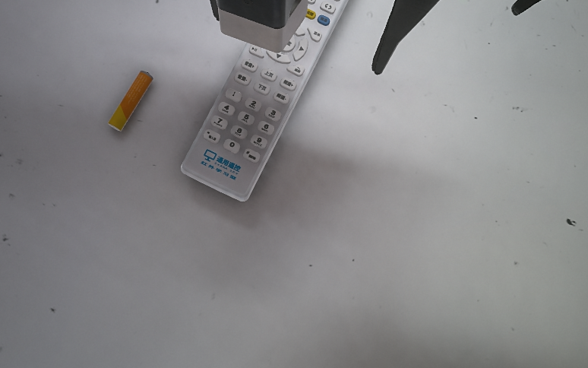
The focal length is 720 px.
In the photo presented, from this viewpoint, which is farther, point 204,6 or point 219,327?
point 204,6

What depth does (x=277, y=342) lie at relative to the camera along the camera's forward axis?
47.2cm

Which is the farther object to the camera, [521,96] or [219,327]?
[521,96]

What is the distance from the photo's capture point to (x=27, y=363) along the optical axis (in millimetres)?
461

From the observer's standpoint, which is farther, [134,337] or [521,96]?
[521,96]

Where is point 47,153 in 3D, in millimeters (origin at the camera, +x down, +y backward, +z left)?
(-20, -486, 165)

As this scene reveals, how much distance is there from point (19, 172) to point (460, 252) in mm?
301

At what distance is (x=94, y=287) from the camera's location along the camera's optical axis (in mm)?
472

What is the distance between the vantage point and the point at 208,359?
0.467m

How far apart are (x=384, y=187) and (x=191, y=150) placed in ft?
0.437

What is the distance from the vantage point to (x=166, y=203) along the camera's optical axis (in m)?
0.485

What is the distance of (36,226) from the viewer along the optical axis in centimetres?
47.7

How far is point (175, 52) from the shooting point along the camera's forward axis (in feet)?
1.655

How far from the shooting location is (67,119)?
49.2cm

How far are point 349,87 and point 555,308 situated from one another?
0.206m

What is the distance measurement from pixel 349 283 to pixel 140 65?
8.16 inches

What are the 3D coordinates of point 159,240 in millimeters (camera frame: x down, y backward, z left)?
(38, -480, 89)
